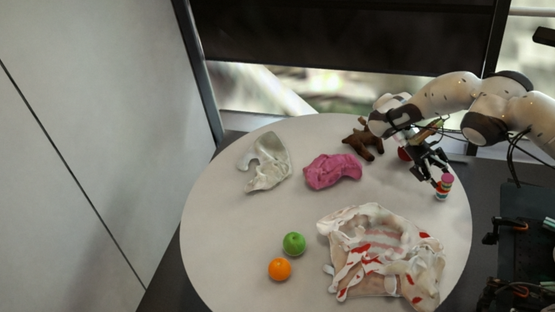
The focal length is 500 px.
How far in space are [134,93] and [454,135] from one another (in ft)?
6.085

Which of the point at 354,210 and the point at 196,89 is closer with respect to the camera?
the point at 354,210

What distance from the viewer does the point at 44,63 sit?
169.0cm

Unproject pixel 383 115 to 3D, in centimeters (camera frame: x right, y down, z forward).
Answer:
(32.6, -12.5, 153.4)

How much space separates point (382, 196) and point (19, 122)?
1.233 meters

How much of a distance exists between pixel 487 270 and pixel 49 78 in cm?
204.2

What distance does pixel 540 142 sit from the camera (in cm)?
115.8

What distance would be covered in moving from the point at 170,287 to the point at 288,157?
1035mm

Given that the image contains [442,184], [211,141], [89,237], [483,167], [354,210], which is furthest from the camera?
[211,141]

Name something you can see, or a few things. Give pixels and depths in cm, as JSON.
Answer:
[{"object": "orange fruit", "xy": [276, 266], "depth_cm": 156.2}, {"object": "moose toy", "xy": [367, 138], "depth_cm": 191.2}, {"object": "green toy fruit", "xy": [296, 247], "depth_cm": 160.2}, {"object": "pink cloth", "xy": [324, 173], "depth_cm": 182.1}, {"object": "crumpled cloth", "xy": [274, 164], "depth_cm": 188.9}]

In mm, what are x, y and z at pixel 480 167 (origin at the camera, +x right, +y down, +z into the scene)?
(1130, 66, 2781)

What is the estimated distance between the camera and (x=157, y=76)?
93.78 inches

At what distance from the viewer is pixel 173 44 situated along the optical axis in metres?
2.497

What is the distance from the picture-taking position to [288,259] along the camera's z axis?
1644 mm

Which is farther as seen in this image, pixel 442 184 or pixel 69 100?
pixel 69 100

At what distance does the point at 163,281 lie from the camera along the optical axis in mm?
2542

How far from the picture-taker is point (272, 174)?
1.866 meters

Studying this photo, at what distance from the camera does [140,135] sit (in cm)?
230.4
